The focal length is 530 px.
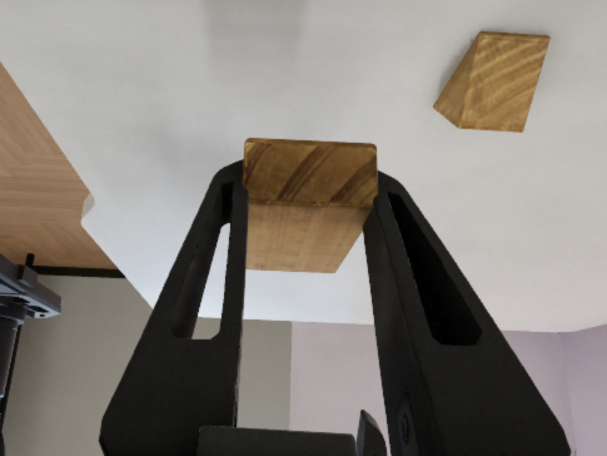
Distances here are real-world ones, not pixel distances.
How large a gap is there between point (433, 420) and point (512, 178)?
0.828 feet

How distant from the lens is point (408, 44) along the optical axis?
192mm

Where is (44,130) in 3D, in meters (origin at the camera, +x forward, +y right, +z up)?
(1.761, -0.886, 0.332)

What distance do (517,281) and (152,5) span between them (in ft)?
1.458

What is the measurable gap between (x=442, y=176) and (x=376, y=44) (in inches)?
4.79

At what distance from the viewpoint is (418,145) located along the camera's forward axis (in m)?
0.264

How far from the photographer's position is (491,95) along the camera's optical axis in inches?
7.64

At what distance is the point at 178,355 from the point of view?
0.076 metres

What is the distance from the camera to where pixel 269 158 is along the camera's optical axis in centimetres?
11.5

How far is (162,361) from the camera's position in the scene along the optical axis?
7.5cm

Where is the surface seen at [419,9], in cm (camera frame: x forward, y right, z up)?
(17.5, 3.7, 7.1)

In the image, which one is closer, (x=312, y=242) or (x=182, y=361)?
(x=182, y=361)

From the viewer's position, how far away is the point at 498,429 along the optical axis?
0.232ft

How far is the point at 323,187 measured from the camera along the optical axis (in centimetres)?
11.5

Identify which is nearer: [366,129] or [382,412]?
[366,129]

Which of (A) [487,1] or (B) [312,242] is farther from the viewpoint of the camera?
(A) [487,1]

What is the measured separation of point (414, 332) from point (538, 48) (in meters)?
0.144

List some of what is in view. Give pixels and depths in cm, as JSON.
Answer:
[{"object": "wooden rectangular building block", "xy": [304, 212], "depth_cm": 11.7}]
